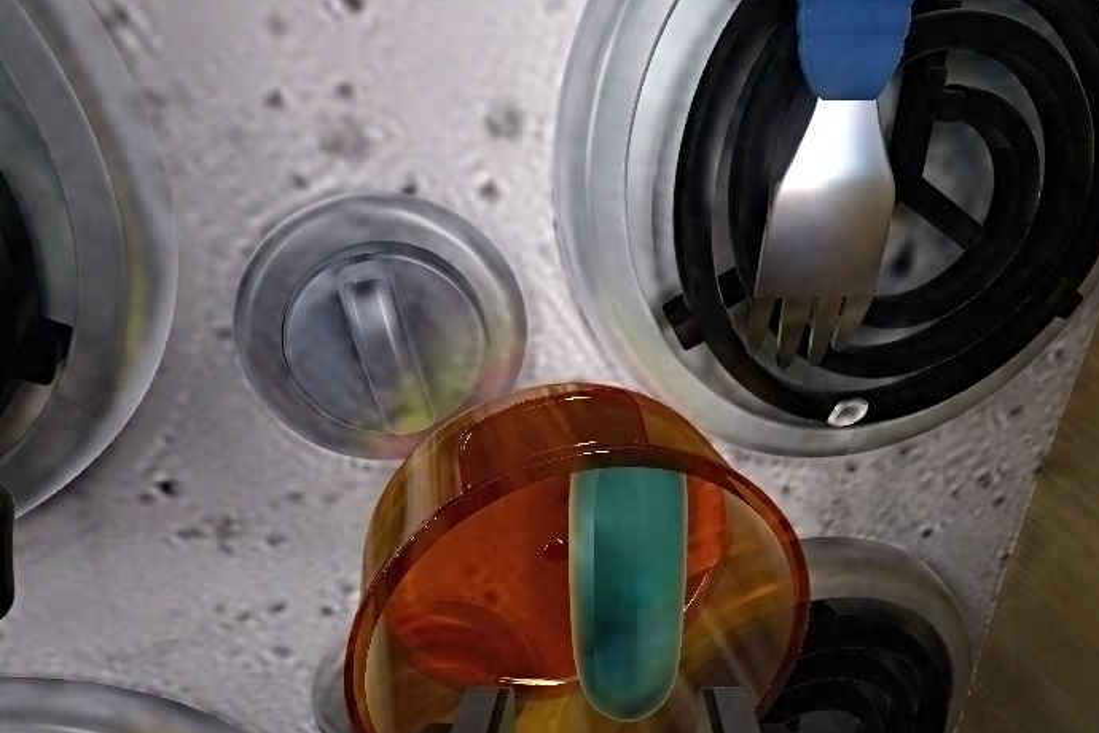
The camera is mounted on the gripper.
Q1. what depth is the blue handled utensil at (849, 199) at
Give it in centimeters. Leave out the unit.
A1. 12.5

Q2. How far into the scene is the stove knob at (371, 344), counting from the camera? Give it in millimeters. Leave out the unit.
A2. 121

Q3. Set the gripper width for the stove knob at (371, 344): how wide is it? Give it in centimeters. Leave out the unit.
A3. 3.5

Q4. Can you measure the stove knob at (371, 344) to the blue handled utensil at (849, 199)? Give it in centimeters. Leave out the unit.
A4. 8.6

